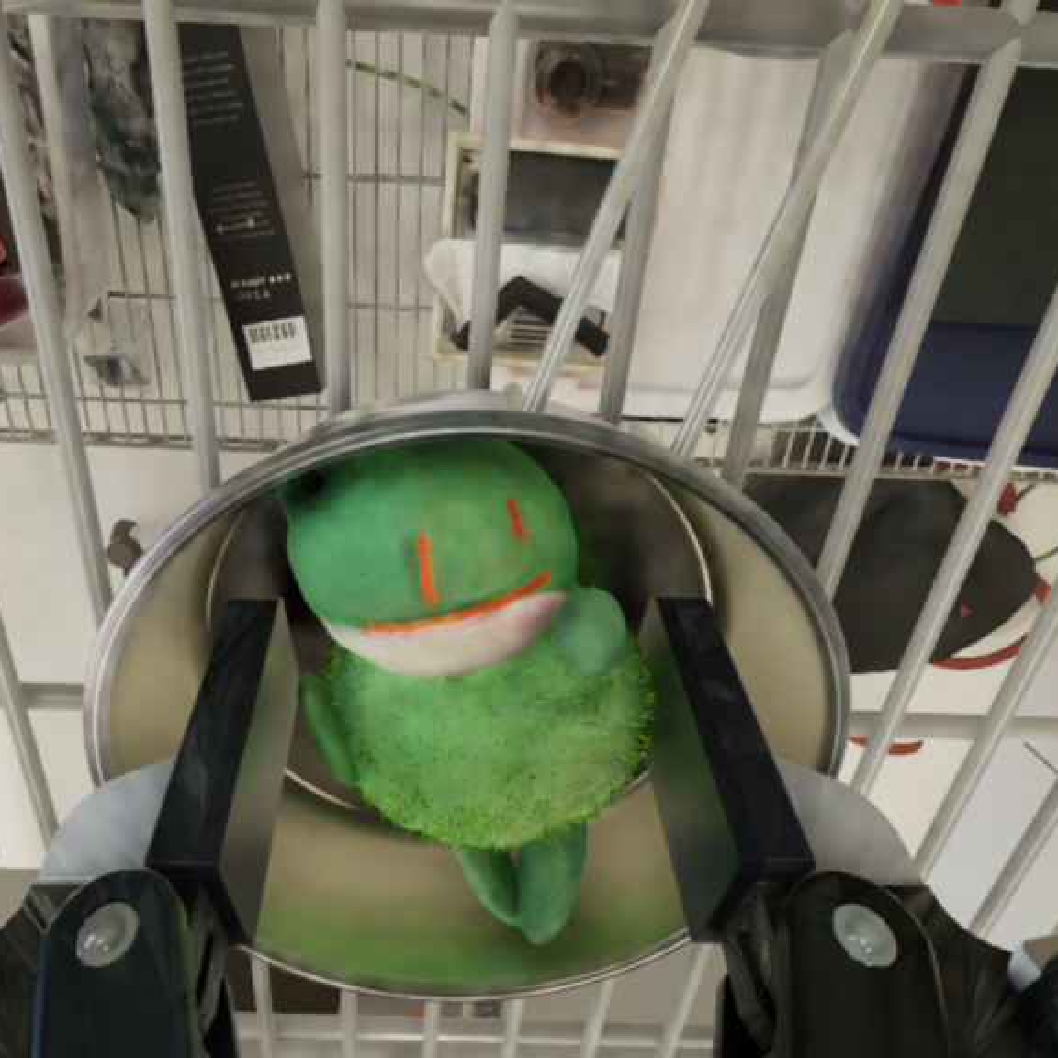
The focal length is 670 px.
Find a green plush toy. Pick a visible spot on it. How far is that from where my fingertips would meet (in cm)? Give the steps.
Where the fingertips would meet: pixel (464, 624), depth ≈ 10.4 cm
Green plush toy: pixel (450, 640), depth ≈ 7.5 cm
Ahead = object depth - fingertip depth = 7.5 - 10.4 = -2.9 cm
Right of the fingertips ≈ -0.3 cm
Down from the fingertips ≈ -0.2 cm
Straight-line distance = sqrt(ahead^2 + right^2 + down^2) = sqrt((-2.9)^2 + (-0.3)^2 + (-0.2)^2) = 2.9 cm
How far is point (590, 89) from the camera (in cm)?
42.5
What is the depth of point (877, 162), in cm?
46.2
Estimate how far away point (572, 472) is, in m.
0.099
